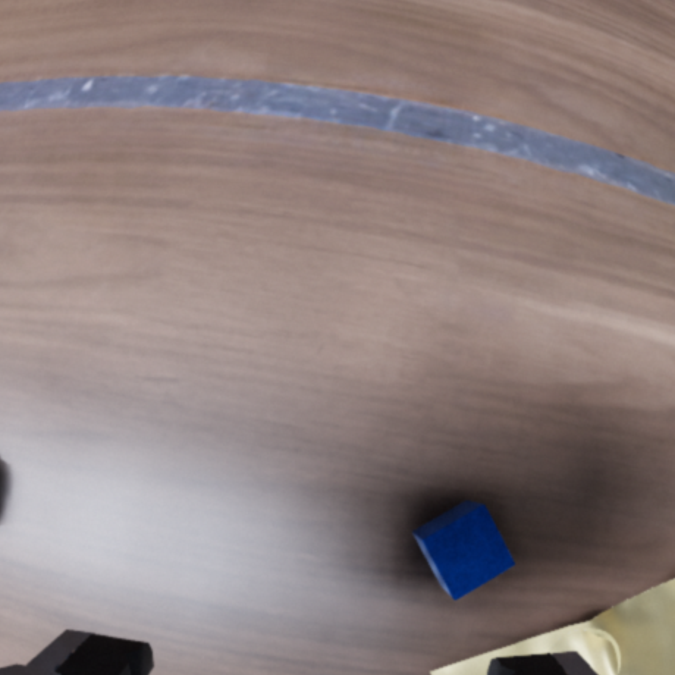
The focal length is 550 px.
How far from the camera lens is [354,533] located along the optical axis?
197 millimetres

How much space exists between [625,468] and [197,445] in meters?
0.176

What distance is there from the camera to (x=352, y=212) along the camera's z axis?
0.743 feet

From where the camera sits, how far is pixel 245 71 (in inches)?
9.61

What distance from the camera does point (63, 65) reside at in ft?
0.812

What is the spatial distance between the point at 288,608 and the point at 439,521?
67mm

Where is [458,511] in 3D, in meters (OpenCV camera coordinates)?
(0.044, 0.062, 0.187)

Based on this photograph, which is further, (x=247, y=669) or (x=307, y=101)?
(x=307, y=101)

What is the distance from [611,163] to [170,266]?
20.8cm

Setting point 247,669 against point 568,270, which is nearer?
point 247,669

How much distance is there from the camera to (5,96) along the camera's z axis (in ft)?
0.800

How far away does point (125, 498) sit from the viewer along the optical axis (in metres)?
0.199

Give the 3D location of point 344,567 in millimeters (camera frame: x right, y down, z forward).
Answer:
(3, 86, 194)

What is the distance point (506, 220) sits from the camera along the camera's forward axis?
0.227 m

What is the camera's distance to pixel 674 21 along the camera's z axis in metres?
0.266

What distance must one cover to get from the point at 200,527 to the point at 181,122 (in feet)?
0.587

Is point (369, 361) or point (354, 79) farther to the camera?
point (354, 79)
